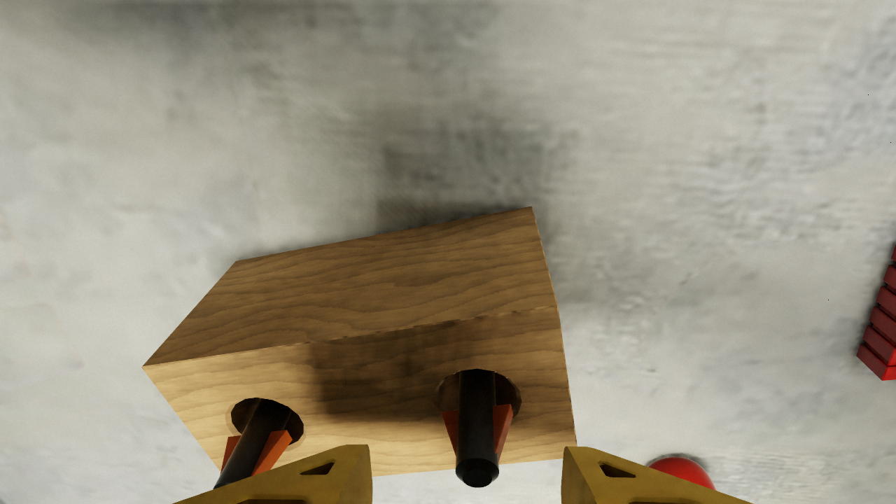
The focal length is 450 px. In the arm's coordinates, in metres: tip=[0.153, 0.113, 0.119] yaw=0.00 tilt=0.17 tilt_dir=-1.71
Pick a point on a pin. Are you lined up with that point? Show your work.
Pin: pixel (479, 419)
Spot straight below the gripper: (469, 307)
Gap right in the picture ≈ 0.002 m
Gap up in the picture ≈ -0.002 m
Picture right, in the arm's axes = (cos(yaw), sin(yaw)) = (cos(0.00), sin(0.00)) = (1.000, 0.000)
Picture up, in the arm's axes = (-sin(yaw), cos(yaw)) = (0.000, 1.000)
Move = gap right × picture right + gap up × picture up = 0.002 × (1.000, 0.000) + (-0.002) × (0.000, 1.000) = (0.002, -0.002) m
Goal = tip + move = (0.153, 0.113) + (0.002, -0.002) = (0.155, 0.111) m
Distance to move = √(0.002² + (-0.002)²) = 0.003 m
Lined up (within 0.02 m)? 0.003 < 0.02, so yes
